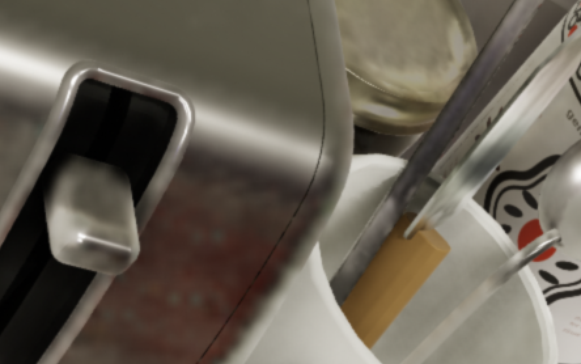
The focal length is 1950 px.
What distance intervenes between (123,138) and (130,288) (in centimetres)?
3.8

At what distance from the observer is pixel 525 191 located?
0.62m

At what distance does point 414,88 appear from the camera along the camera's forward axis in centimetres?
61.2

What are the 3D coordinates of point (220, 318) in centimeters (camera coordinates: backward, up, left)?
(-44.3, -3.1, 1.6)

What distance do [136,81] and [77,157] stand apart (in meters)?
0.02

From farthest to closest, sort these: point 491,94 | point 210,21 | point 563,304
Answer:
point 491,94 > point 563,304 > point 210,21

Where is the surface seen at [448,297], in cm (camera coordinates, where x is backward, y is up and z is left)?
(-58.3, -3.5, -4.7)

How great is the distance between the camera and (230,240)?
0.43 metres

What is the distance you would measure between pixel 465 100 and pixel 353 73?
0.06 meters

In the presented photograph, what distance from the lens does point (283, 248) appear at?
0.44 meters

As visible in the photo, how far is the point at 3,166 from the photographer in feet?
1.30

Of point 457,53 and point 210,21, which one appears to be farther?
point 457,53

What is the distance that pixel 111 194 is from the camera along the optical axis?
1.323ft

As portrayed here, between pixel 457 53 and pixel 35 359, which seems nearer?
pixel 35 359

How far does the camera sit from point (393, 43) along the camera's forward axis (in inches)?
24.37

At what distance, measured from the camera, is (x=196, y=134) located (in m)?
0.41

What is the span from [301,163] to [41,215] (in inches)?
2.27

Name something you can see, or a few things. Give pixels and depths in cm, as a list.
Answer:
- long utensil (501, 45): 54.1 cm
- wooden handled utensil (395, 269): 55.4 cm
